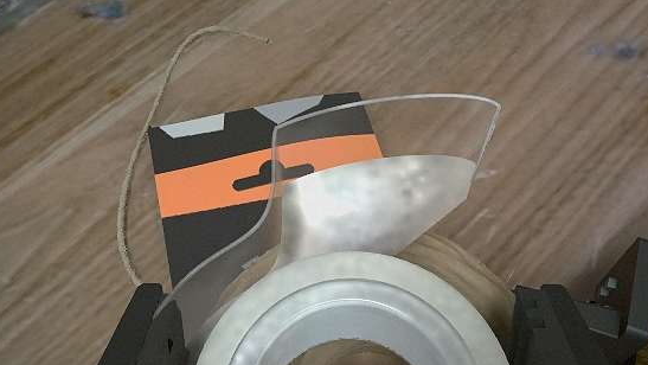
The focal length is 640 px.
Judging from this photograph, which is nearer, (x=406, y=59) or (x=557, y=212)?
(x=557, y=212)

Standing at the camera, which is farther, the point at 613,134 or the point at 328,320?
the point at 613,134

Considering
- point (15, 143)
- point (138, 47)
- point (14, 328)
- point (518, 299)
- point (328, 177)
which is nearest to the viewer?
point (518, 299)

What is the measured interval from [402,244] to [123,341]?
5.2cm

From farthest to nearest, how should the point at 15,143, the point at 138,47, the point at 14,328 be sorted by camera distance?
the point at 138,47 > the point at 15,143 > the point at 14,328

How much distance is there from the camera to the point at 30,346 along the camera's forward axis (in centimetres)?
22.4

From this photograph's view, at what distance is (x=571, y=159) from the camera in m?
0.258

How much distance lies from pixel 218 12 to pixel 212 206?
10.3cm

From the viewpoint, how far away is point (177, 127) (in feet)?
0.858

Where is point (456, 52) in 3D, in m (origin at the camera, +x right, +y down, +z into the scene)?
(0.059, -0.058, 0.284)

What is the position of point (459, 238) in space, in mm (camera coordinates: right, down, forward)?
(51, 21, 242)

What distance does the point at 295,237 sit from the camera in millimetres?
117

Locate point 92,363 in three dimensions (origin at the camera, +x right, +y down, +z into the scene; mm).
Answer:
(-79, 62, 222)

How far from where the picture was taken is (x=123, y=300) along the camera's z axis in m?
0.232

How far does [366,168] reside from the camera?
0.407 ft

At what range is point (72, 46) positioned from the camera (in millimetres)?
287

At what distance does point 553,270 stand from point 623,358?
0.076 meters

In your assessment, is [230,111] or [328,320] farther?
[230,111]

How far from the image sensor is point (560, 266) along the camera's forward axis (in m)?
0.237

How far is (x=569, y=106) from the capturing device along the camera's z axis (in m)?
0.271

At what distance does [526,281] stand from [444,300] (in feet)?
0.507

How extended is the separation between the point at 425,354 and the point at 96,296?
0.554ft

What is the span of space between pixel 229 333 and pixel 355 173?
45 millimetres
